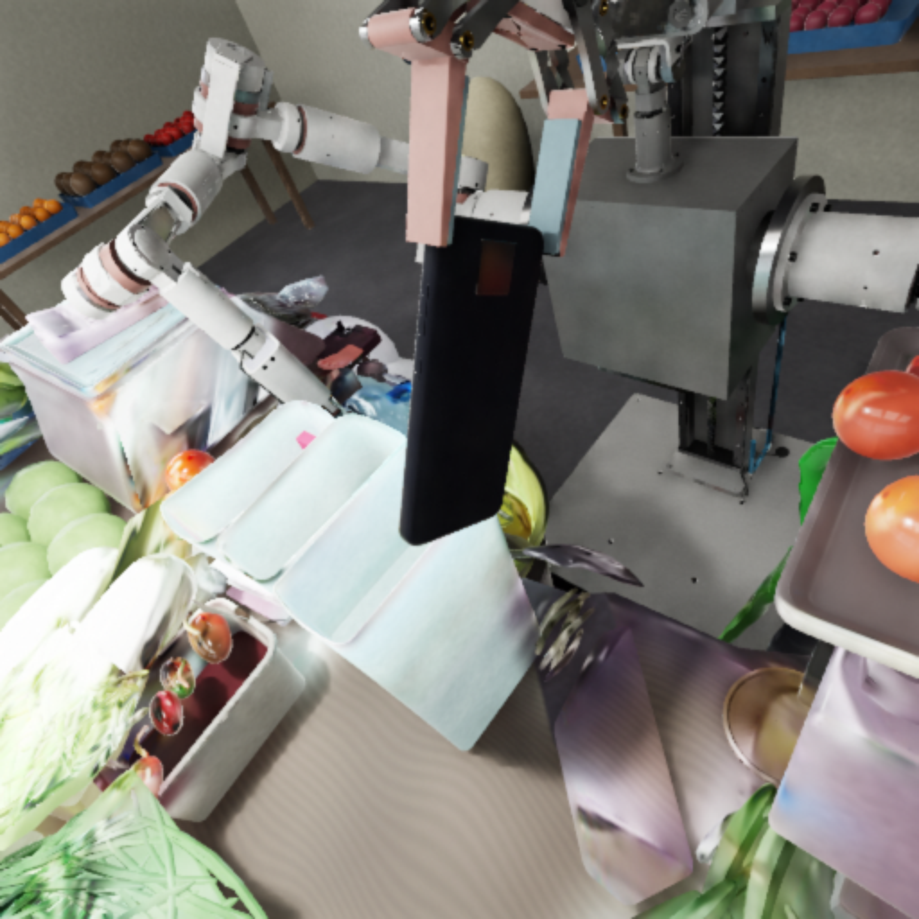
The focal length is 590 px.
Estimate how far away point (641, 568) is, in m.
1.220
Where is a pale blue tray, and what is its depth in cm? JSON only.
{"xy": [110, 367], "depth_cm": 66.3}
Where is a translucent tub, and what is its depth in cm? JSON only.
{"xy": [277, 541], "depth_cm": 49.2}
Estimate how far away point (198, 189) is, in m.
0.648
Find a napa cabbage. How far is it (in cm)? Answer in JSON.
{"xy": [151, 600], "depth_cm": 60.0}
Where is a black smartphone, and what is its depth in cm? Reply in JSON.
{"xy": [460, 490], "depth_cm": 31.0}
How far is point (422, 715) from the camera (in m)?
0.459
